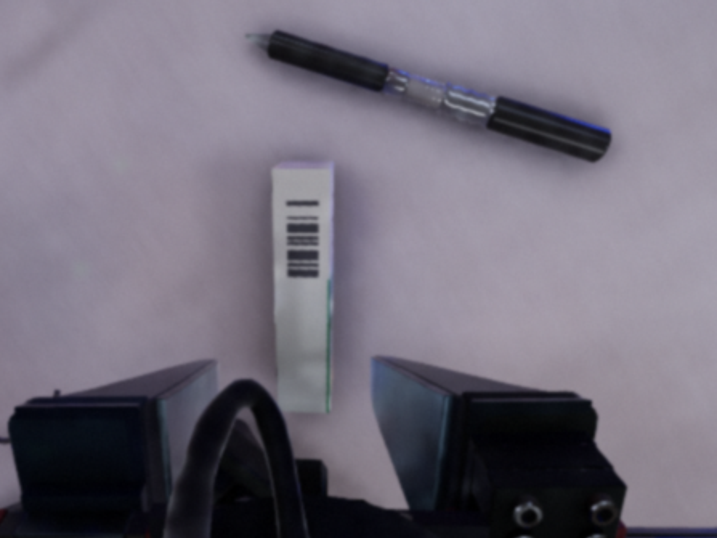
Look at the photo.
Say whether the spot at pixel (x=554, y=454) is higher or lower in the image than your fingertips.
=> lower
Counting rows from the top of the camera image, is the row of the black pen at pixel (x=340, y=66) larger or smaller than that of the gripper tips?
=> smaller
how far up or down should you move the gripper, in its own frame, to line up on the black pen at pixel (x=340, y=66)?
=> up: 0.095 metres
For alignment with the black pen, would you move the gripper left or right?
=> right
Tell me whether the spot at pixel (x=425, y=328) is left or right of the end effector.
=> right
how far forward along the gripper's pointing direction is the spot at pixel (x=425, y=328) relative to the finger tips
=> about 0.039 metres
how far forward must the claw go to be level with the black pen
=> about 0.037 metres
